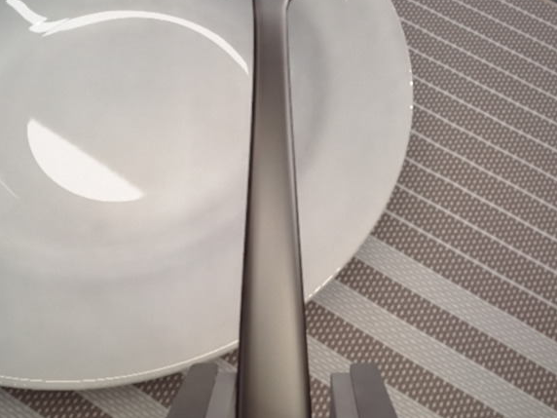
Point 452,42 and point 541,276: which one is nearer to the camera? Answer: It looks like point 541,276 is nearer.
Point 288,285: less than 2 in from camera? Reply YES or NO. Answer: NO.
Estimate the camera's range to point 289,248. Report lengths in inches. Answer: Its depth is about 3.3 in.
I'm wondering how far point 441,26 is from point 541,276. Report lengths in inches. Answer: Around 4.7 in, point to point.
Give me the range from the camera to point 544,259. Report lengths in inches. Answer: 7.6 in.
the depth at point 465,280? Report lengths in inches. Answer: Point 465,280 sits about 7.5 in away.
